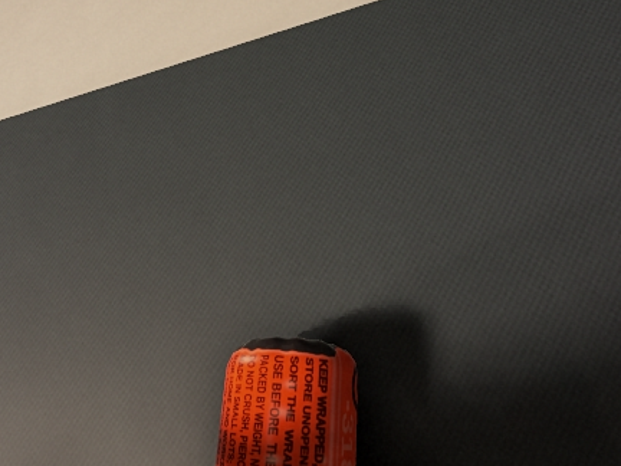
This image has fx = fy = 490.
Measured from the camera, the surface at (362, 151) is 10 centimeters away.
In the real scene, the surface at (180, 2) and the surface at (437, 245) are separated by 9 centimeters, point to point.
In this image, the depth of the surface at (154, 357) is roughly 9 centimeters.
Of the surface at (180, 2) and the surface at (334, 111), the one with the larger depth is the surface at (180, 2).
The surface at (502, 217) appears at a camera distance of 9 centimeters.
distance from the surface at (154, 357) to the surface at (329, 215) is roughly 4 centimeters
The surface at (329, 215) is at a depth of 9 centimeters.
